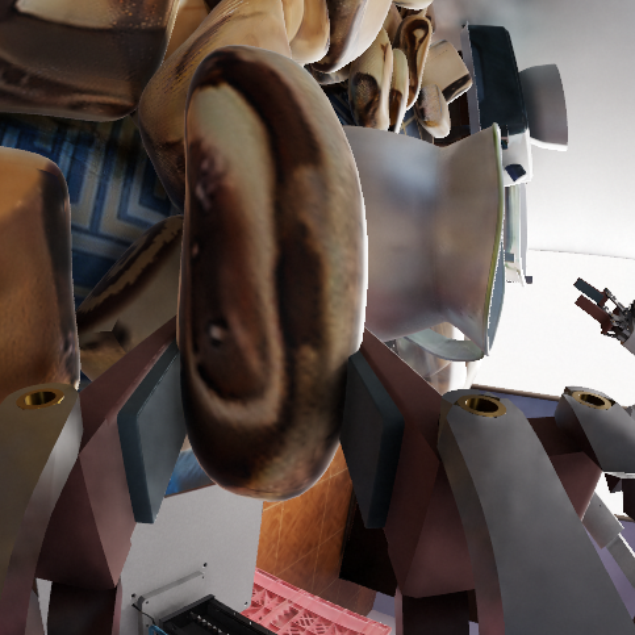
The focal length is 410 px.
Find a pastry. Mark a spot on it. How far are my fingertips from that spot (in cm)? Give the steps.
Where the fingertips would meet: pixel (264, 352), depth ≈ 11.1 cm
Pastry: pixel (275, 184), depth ≈ 7.0 cm
Ahead = object depth − fingertip depth = 7.0 − 11.1 = -4.1 cm
Right of the fingertips ≈ 0.2 cm
Down from the fingertips ≈ -3.0 cm
Total distance = √(ahead² + right² + down²) = √((-4.1)² + 0.2² + (-3.0)²) = 5.1 cm
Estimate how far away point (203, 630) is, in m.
0.663
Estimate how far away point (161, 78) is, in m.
0.142
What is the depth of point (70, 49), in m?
0.119
